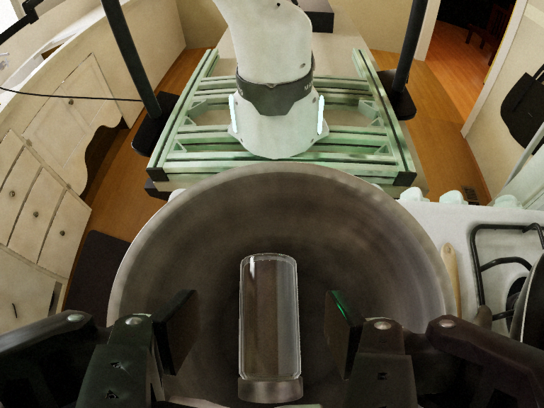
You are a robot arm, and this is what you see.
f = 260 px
sensor-to-drawer near (59, 235) distance: 1094 millimetres
distance from the drawer near (59, 235) to the cabinet door near (54, 132): 575 millimetres
camera range to the spice jar near (263, 285): 157 millimetres
deeper of the cabinet door near (54, 132) and pixel (500, 280): the cabinet door near (54, 132)
viewer distance to pixel (15, 112): 716 millimetres
more distant: pixel (357, 330) or pixel (275, 114): pixel (275, 114)
shallower of pixel (339, 237) and pixel (287, 82): pixel (339, 237)
pixel (303, 47) depth: 289 millimetres
